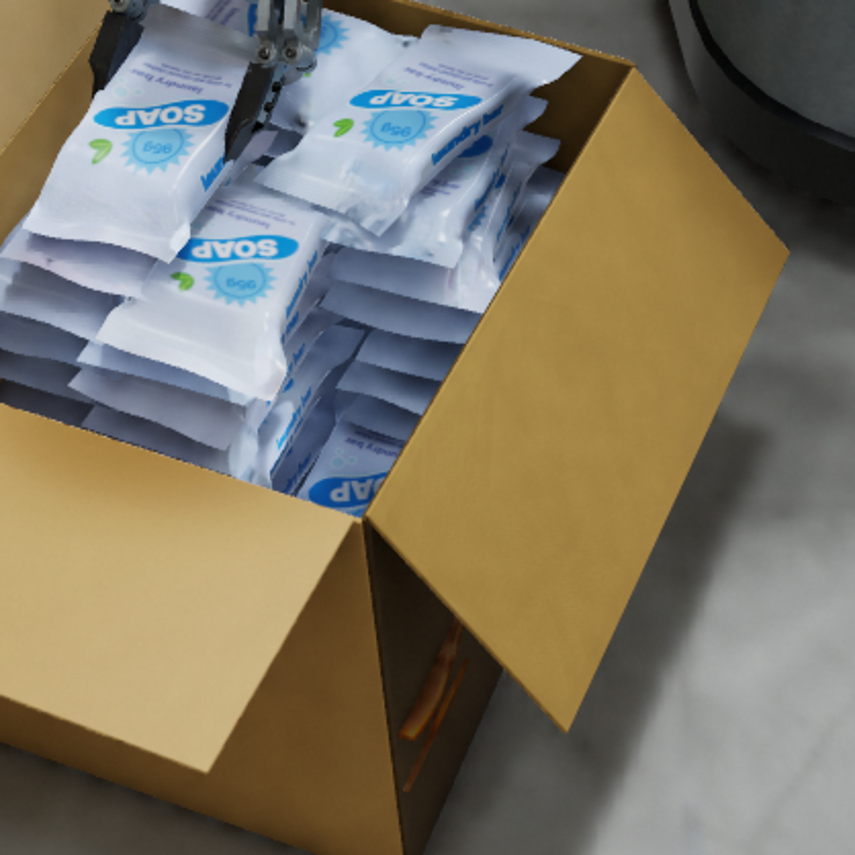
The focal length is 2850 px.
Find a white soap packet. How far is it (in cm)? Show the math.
Location: (172, 123)
Edges: (91, 104), (220, 182)
Size in pixels = sqrt((220 - 91)^2 + (182 - 104)^2) = 151 px
Actual size: about 7.4 cm
Distance = focal length * actual size / size in pixels = 2850 * 7.4 / 151 = 139.7 cm
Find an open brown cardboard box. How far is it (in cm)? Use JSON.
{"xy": [641, 322], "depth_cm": 136.1}
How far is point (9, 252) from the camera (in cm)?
135.7
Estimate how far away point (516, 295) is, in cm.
129.9
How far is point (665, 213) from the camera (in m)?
1.392
